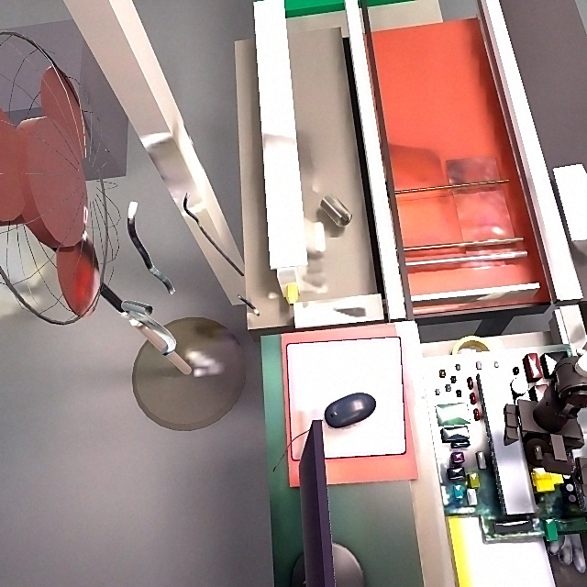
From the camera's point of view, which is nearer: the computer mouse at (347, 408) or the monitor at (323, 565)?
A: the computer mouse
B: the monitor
B
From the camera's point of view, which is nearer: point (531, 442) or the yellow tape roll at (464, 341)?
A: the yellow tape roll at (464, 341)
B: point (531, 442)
B
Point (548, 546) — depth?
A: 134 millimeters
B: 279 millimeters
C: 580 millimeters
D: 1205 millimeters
D
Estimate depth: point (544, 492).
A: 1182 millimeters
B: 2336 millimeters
A
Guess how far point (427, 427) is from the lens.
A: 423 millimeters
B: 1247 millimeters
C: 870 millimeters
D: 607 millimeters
B
